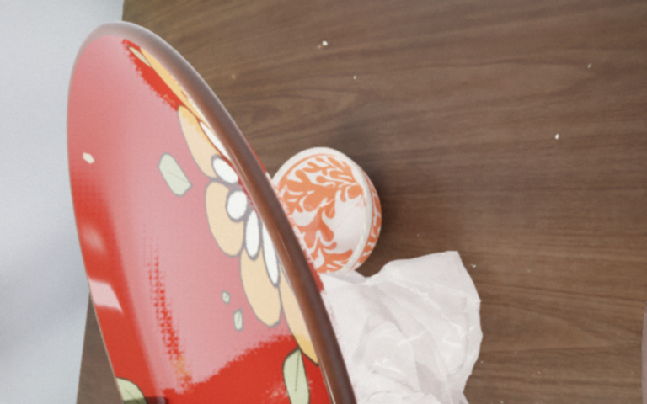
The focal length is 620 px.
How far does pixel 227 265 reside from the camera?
142 millimetres

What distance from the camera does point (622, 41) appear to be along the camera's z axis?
43.2cm

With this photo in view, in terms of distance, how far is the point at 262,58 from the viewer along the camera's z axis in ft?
2.16

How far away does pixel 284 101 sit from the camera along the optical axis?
24.78 inches

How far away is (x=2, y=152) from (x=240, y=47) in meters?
0.35

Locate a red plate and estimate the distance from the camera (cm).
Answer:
[227, 272], 14.3 cm

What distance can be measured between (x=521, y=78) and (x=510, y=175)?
7.5 centimetres

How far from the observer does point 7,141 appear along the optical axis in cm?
79.4

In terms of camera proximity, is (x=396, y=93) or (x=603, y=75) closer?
(x=603, y=75)

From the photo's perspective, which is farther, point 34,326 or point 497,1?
point 34,326

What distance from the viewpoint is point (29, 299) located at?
81.1 centimetres

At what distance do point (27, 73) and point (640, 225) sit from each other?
744mm

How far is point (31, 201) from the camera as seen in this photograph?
2.678 ft

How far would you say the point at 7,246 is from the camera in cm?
79.0

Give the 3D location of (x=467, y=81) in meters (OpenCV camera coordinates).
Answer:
(0.116, -0.097, 0.503)

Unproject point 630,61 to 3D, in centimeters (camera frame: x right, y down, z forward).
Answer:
(21.0, -9.6, 42.7)

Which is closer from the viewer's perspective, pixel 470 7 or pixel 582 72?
pixel 582 72

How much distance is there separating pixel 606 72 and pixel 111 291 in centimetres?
37.0
